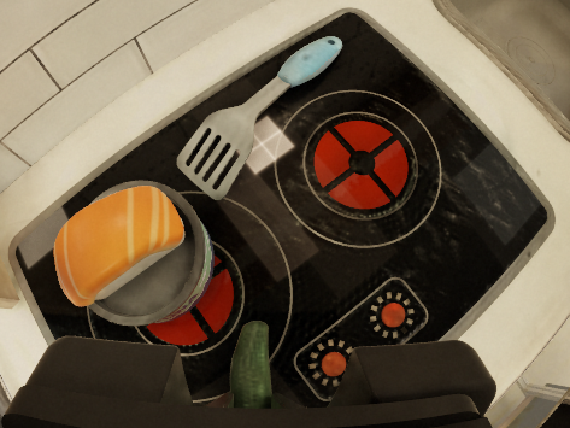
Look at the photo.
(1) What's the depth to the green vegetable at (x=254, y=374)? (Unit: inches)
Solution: 5.8in.
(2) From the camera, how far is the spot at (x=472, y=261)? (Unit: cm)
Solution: 18.4cm.
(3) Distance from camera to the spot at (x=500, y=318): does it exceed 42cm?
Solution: No.
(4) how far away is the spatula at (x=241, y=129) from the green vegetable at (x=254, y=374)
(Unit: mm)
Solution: 116mm.
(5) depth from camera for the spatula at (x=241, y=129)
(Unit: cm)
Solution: 18.8cm.
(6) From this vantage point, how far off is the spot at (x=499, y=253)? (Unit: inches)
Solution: 7.3in.
